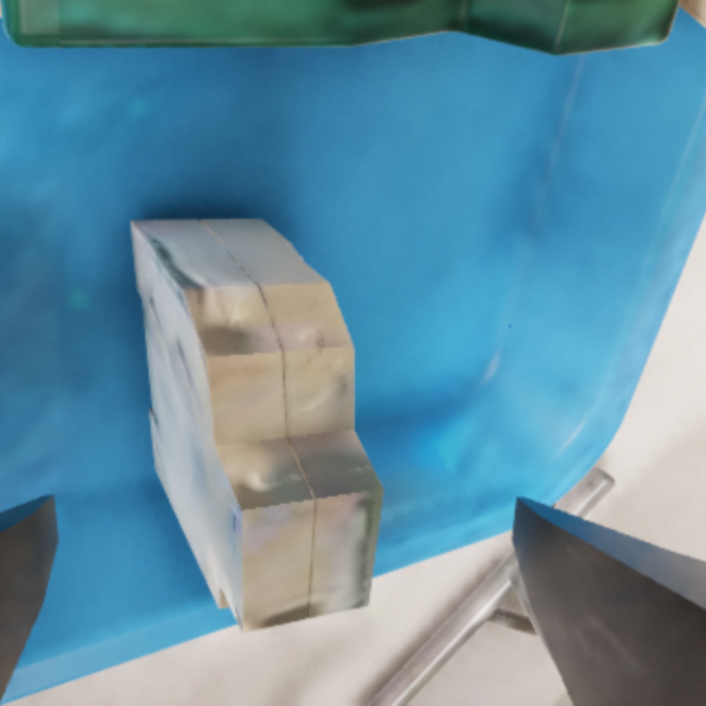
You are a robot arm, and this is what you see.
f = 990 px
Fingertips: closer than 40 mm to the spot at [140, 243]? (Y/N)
N
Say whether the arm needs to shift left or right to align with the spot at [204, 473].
left
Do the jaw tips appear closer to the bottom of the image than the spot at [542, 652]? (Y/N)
N
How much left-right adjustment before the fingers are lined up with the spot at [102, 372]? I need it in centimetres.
left by 3.8 cm
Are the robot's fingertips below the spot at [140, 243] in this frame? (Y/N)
Y
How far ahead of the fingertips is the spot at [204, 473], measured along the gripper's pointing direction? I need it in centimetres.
0.6 cm
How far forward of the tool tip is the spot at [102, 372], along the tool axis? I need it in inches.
1.4 in
